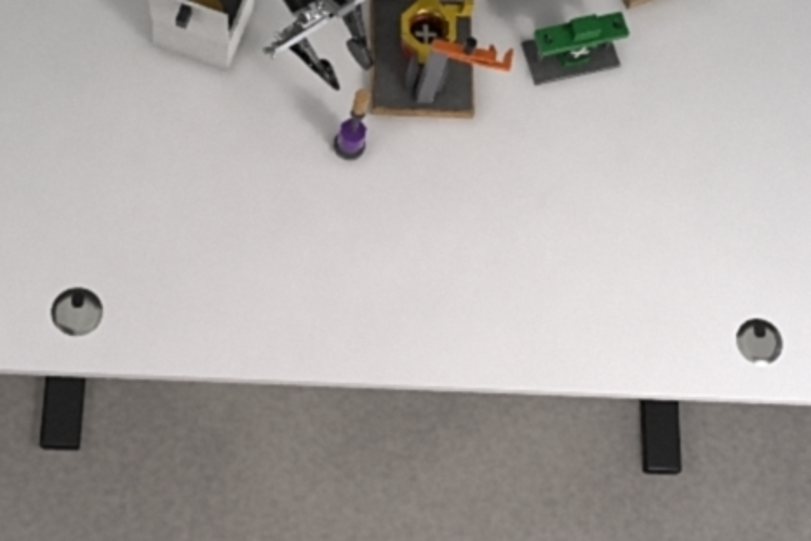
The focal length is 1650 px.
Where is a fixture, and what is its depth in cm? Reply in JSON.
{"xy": [432, 70], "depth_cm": 227.7}
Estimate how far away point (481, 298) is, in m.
2.306
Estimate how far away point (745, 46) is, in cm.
251.1
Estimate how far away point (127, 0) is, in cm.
239.4
